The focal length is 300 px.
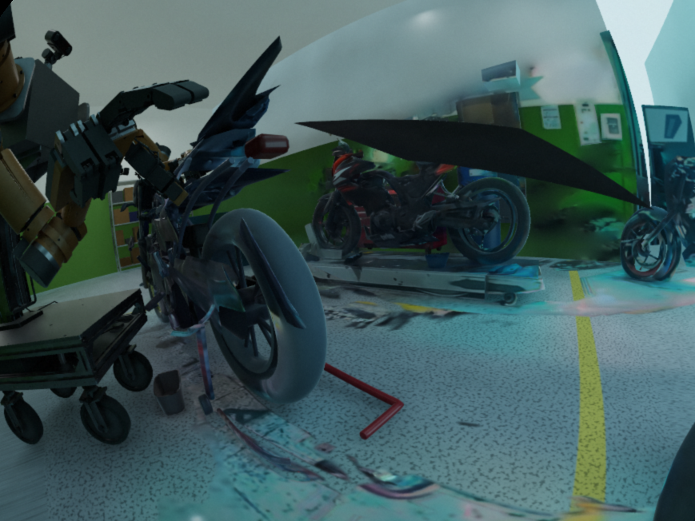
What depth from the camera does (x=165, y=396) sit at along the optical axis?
80.4cm

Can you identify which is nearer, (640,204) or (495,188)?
(640,204)

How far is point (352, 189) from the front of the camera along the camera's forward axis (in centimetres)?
229.6

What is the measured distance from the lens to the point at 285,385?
2.406 ft

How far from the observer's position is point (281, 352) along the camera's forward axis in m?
0.69

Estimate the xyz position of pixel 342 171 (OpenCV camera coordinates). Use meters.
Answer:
(-0.039, -0.678, 2.241)

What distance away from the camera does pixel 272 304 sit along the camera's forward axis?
66.2cm

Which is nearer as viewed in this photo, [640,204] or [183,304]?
[640,204]

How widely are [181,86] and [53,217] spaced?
1.318ft

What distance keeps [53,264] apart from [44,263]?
0.02m

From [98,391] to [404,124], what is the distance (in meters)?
1.02

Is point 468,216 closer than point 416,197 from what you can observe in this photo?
Yes

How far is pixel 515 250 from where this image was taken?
1694mm

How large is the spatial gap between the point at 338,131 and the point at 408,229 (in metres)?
1.67

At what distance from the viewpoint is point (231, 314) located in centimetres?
81.1

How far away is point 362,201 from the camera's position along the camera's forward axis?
232.0cm

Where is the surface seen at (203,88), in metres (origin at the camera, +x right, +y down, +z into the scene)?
(-0.147, -0.176, 0.252)
